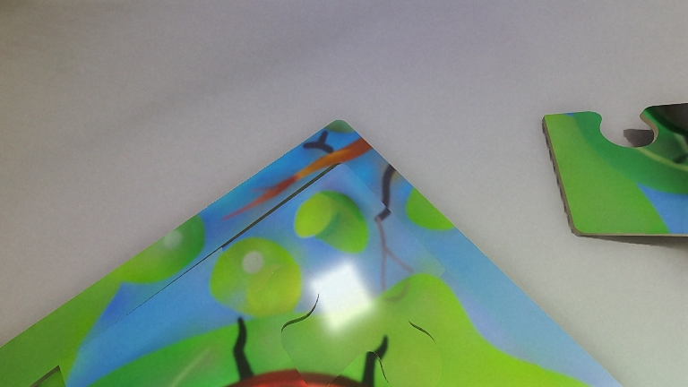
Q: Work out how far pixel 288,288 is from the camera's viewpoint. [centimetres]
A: 7
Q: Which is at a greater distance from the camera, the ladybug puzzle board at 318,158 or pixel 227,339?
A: ladybug puzzle board at 318,158
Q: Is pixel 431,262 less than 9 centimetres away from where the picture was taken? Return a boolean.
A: true
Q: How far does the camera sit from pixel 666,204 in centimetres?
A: 8
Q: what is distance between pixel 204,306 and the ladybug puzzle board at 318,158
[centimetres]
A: 5
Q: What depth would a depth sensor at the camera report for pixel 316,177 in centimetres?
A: 9
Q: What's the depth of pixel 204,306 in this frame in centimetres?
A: 7
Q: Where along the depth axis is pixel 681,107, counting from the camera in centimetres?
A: 9
